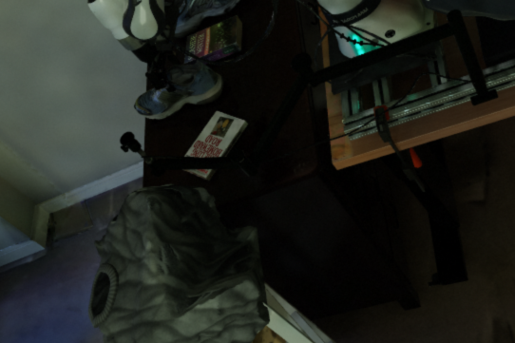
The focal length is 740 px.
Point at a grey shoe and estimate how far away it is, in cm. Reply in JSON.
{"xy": [202, 89], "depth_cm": 196.2}
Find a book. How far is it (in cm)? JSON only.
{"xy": [216, 35], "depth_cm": 208.1}
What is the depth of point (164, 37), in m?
1.794
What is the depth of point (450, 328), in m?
2.108
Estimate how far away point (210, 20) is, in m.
2.183
